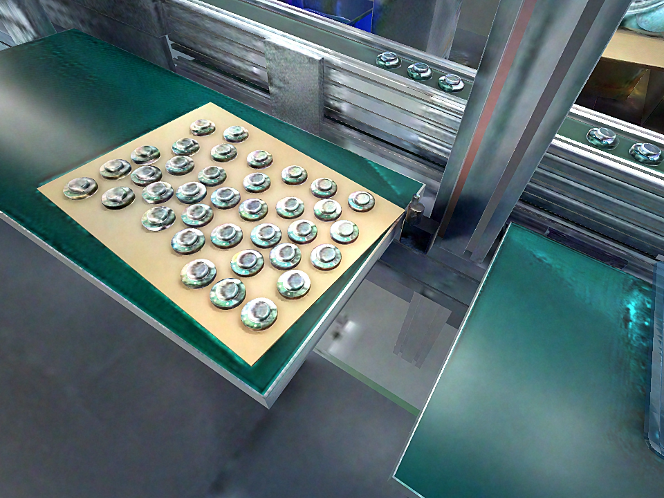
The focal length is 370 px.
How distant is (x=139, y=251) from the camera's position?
398mm

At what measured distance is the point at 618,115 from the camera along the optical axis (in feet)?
1.989

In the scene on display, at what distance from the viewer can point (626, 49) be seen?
0.525 metres

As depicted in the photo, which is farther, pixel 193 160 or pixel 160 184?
pixel 193 160

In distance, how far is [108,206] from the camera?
1.408 ft

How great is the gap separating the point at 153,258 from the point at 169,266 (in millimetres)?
22

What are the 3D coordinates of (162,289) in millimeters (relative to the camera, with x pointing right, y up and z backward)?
(-163, -39, -370)

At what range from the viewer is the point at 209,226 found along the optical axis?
1.380 feet

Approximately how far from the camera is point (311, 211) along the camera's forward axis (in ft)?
1.436

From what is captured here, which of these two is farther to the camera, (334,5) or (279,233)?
(334,5)

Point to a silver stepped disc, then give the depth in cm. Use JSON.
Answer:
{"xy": [122, 200], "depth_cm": 43.4}

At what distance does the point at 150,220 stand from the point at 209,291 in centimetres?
11.3

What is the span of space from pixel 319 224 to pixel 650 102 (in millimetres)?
648

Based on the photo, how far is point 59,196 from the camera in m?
0.445

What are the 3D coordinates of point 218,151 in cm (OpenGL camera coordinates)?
(-14.6, 12.6, -48.5)

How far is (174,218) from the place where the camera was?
16.65 inches

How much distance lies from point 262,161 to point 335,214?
130 mm
